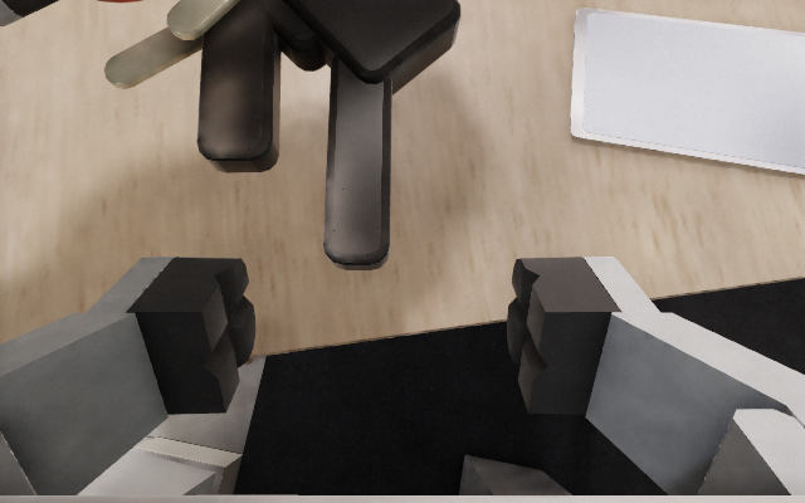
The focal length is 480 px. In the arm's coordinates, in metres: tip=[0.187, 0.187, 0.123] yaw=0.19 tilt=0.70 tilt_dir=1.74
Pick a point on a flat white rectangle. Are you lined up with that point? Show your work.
Flat white rectangle: at (738, 69)
Going straight down, the gripper lands at: (386, 320)
Gap right in the image ~ 0.135 m
Gap up in the image ~ 0.096 m
Image right, in the arm's axes = (cos(yaw), sin(yaw)) = (cos(0.19), sin(0.19)) = (0.982, 0.189)
Image up, in the arm's axes = (-sin(yaw), cos(yaw)) = (-0.189, 0.982)
Move = gap right * image right + gap up * image up = 0.135 * (0.982, 0.189) + 0.096 * (-0.189, 0.982) = (0.114, 0.120) m
Target = tip + move = (0.187, 0.187) + (0.114, 0.120) = (0.301, 0.307) m
Length of the move = sqrt(0.114**2 + 0.120**2) = 0.166 m
Lined up (within 0.02 m)? 0.166 >= 0.02, so no
